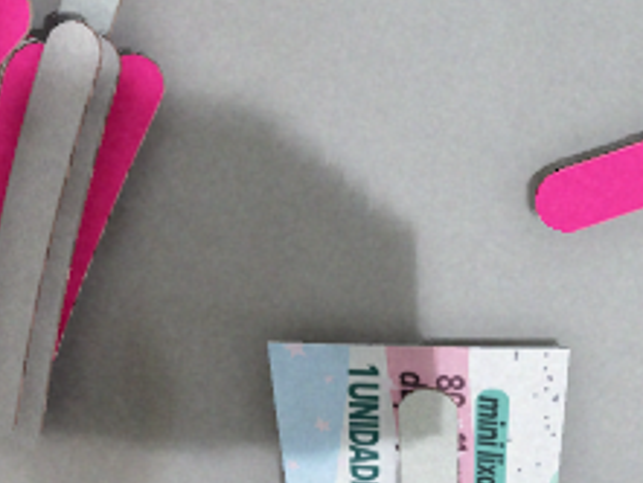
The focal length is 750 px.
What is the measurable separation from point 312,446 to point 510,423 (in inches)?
1.39

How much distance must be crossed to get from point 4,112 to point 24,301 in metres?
0.03

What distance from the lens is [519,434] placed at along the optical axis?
4.80 inches

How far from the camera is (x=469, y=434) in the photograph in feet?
0.41

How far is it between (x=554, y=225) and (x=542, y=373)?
0.084ft

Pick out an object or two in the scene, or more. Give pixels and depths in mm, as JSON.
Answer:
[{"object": "card", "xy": [493, 472], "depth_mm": 126}, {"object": "loose stick", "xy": [4, 388], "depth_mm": 132}]

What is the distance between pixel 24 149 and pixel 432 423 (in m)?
0.08

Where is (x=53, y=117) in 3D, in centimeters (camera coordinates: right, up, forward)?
(-4.2, 1.9, 11.2)

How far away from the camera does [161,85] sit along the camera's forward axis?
11.3 centimetres

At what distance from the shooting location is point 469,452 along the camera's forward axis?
125 mm

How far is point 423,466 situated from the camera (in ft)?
0.41

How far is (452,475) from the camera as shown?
0.412ft

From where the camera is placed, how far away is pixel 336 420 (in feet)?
0.42

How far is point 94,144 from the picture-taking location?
11.5 cm

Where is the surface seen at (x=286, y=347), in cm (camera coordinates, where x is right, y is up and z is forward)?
(-0.6, -1.8, 12.4)
